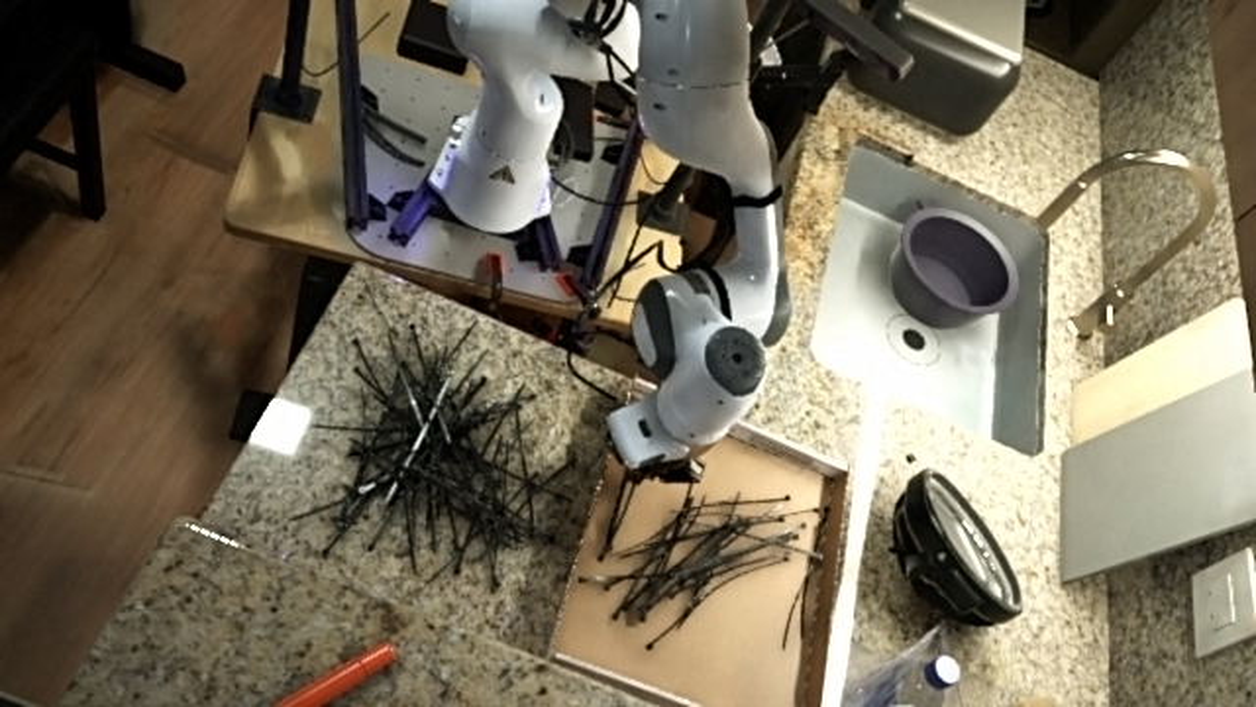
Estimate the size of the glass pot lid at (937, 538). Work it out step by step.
Real size ≈ 19.7 cm
Edges: (904, 490), (996, 624)
Apparent size = √((996 − 904)² + (624 − 490)²) = 163 px
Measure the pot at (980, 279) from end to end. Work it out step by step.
Real size ≈ 22.6 cm
Edges: (896, 245), (1012, 303)
Apparent size = √((1012 − 896)² + (303 − 245)²) = 130 px
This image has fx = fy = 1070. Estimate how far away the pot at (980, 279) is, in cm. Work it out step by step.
Depth = focal length × real size / apparent size = 1070 × 22.6 / 130 = 186.0 cm
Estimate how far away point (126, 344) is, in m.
2.20
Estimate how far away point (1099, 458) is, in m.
1.60
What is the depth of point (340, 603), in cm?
107.9
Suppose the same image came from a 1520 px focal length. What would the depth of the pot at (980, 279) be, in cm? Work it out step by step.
Depth = focal length × real size / apparent size = 1520 × 22.6 / 130 = 264.2 cm
